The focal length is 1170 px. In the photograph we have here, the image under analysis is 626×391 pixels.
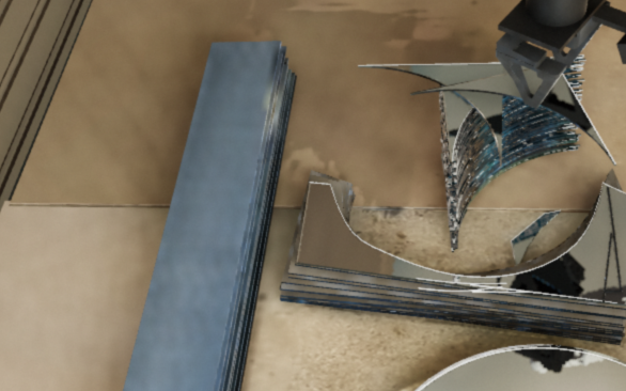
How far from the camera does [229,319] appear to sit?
3.883 ft

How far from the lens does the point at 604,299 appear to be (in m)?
1.165

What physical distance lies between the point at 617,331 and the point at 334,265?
295mm

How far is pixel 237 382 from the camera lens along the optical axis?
1183 mm

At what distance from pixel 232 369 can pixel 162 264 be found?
0.472ft

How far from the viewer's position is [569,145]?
1362 millimetres

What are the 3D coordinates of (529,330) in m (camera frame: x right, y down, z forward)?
(0.220, 0.138, 1.193)

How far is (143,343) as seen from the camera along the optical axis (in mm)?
1170

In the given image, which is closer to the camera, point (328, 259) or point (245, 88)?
point (328, 259)

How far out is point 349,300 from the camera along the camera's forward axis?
1229 millimetres

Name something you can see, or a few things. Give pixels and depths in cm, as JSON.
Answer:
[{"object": "curved mirror offcut", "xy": [554, 103], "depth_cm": 117.6}]

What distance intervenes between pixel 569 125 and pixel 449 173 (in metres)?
0.215

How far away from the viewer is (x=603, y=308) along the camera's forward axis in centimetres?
116.7

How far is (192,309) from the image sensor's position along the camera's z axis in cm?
119.3

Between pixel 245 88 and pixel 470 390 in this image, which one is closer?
pixel 470 390

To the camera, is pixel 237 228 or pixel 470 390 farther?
pixel 237 228

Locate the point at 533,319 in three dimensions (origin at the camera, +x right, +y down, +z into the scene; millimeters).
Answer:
(222, 126, 1181)

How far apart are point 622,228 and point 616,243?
0.072ft
